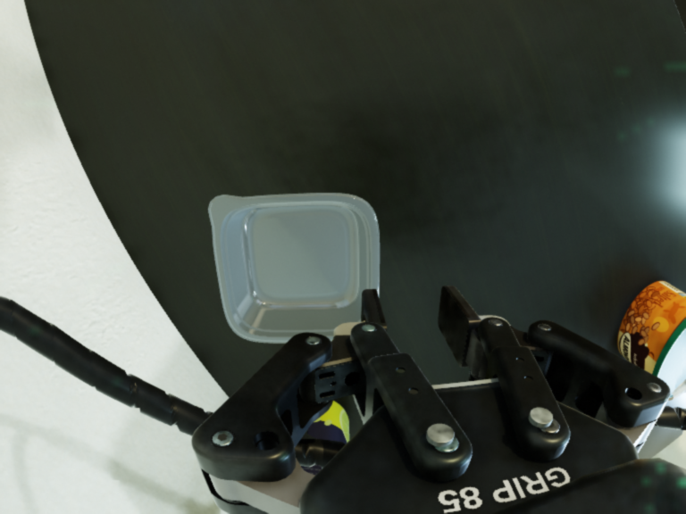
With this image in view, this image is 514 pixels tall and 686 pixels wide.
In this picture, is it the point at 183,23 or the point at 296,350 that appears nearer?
the point at 296,350

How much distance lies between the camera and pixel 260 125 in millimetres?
199

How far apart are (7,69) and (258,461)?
278 mm

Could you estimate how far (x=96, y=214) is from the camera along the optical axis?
0.204 m

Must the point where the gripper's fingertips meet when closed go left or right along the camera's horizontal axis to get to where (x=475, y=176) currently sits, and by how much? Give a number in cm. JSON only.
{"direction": "right", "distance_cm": 5.3}

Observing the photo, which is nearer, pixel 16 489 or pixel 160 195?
pixel 16 489

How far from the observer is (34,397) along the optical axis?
0.362 feet

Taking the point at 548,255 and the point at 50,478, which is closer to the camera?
the point at 50,478

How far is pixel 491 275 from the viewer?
0.233 m

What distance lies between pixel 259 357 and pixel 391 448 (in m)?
0.199

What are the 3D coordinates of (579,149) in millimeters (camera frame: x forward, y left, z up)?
(203, -165, 75)

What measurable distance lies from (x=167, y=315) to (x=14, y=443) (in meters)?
0.156

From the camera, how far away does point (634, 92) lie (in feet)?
0.609

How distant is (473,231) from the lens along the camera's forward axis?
0.222 meters

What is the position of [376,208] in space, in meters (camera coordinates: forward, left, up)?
(0.217, -0.021, 0.030)

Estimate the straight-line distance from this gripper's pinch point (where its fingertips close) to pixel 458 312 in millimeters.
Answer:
32

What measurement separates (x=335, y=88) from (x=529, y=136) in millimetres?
128

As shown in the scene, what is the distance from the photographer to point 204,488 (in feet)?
0.606

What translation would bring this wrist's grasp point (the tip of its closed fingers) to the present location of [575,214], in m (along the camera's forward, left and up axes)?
(0.053, -0.138, 0.054)

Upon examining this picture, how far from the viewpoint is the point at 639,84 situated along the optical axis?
0.183m

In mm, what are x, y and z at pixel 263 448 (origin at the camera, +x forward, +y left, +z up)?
(73, 18, -45)

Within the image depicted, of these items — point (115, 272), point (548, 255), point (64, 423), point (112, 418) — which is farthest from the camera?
point (548, 255)

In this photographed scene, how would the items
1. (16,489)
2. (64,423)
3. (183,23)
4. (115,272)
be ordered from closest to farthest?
1. (16,489)
2. (64,423)
3. (183,23)
4. (115,272)

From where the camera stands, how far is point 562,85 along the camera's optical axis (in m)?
0.188

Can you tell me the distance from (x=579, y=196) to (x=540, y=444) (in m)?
0.216

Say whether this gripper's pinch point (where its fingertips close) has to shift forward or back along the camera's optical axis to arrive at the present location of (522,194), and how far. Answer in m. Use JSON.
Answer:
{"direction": "forward", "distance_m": 0.049}

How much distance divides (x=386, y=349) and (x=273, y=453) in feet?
0.162
